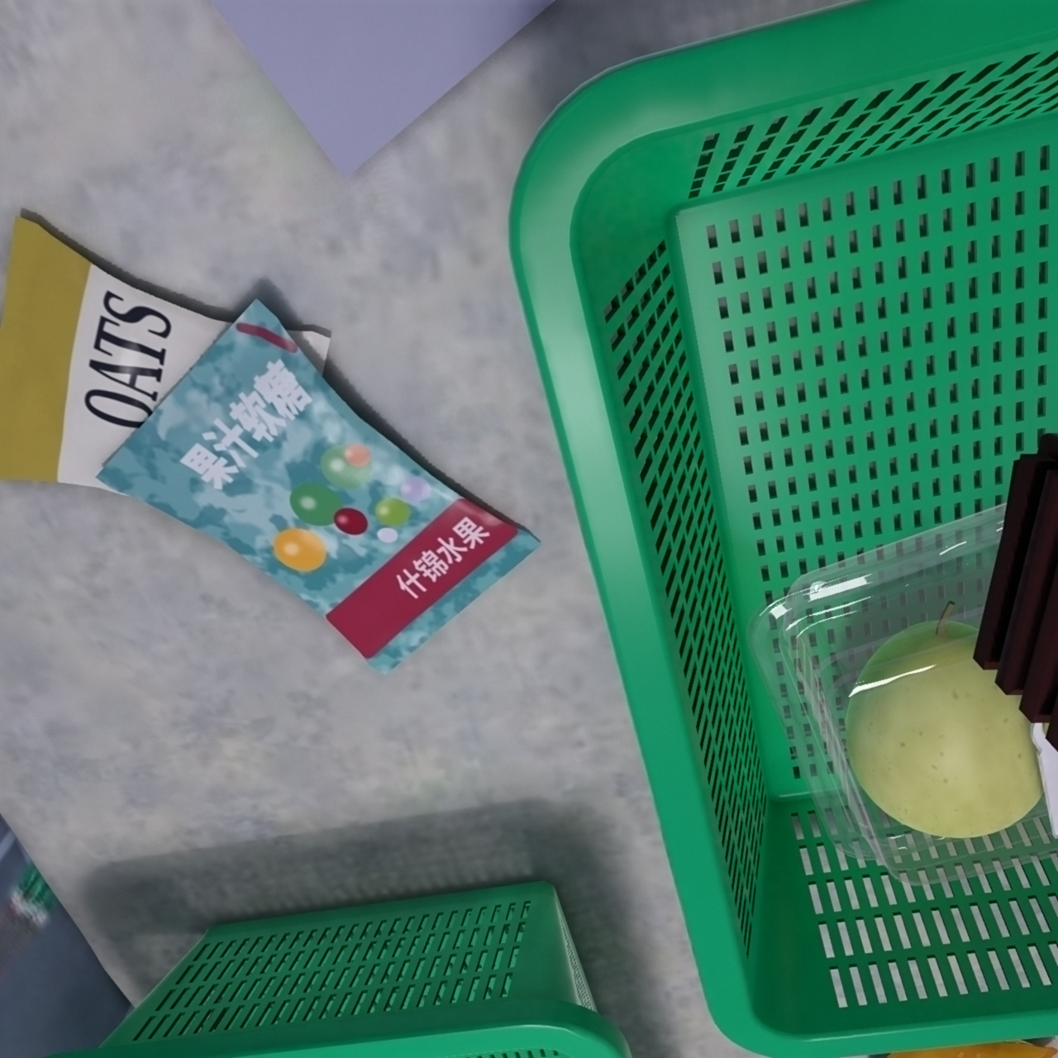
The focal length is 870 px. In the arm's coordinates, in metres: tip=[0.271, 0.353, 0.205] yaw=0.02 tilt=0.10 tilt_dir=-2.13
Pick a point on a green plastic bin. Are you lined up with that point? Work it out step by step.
Green plastic bin: at (724, 849)
Spot straight below the gripper: (527, 262)
Offset right in the image ≈ 0.065 m
Offset up in the image ≈ -0.190 m
Image right, in the arm's axes = (cos(yaw), sin(yaw)) = (cos(0.02), sin(0.02)) = (1.000, 0.020)
Image up, in the arm's axes = (-sin(yaw), cos(yaw)) = (-0.020, 1.000)
Move = offset right * image right + offset up * image up = 0.065 * (1.000, 0.020) + (-0.190) * (-0.020, 1.000) = (0.069, -0.189) m
New position = tip + move = (0.271, 0.353) + (0.069, -0.189) = (0.340, 0.164) m
Distance to move = sqrt(0.069^2 + (-0.189)^2) = 0.201 m
Lined up (within 0.02 m)? 0.201 >= 0.02, so no
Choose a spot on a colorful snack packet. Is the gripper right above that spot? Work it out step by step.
Colorful snack packet: at (333, 478)
Spot straight below the gripper: (527, 262)
Offset right in the image ≈ -0.073 m
Offset up in the image ≈ -0.094 m
Image right, in the arm's axes = (cos(yaw), sin(yaw)) = (cos(0.02), sin(0.02)) = (1.000, 0.020)
Image up, in the arm's axes = (-sin(yaw), cos(yaw)) = (-0.020, 1.000)
Move = offset right * image right + offset up * image up = -0.073 * (1.000, 0.020) + (-0.094) * (-0.020, 1.000) = (-0.071, -0.095) m
New position = tip + move = (0.271, 0.353) + (-0.071, -0.095) = (0.200, 0.258) m
Distance to move = sqrt((-0.071)^2 + (-0.095)^2) = 0.119 m
Lined up (within 0.02 m)? 0.119 >= 0.02, so no
